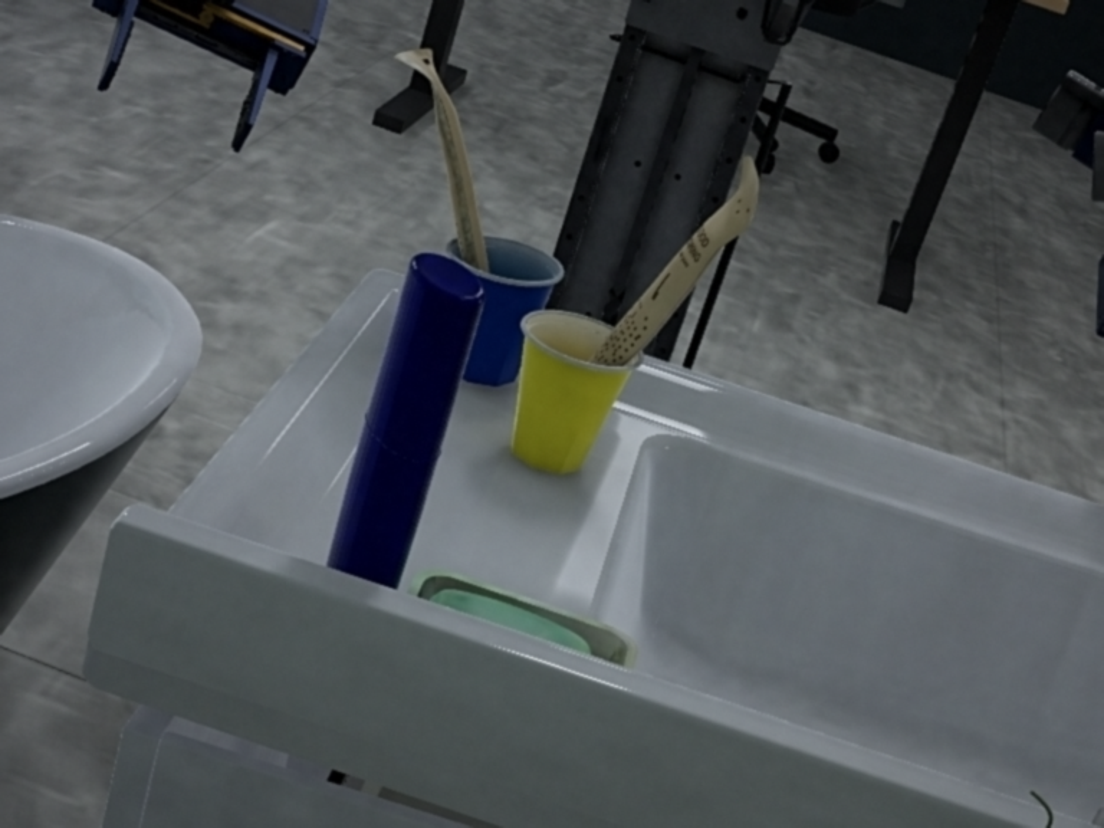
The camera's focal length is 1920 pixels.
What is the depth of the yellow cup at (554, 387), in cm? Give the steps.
Real size ~ 9.6 cm
Opposite edges: (514, 455), (595, 319)
Apparent size = sqrt((595 - 514)**2 + (455 - 319)**2) = 158 px
Distance from the camera = focal length * real size / apparent size = 1920 * 9.6 / 158 = 116.7 cm
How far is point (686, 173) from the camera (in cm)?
183.0
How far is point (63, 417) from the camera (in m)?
1.481
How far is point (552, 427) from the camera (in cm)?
112.0
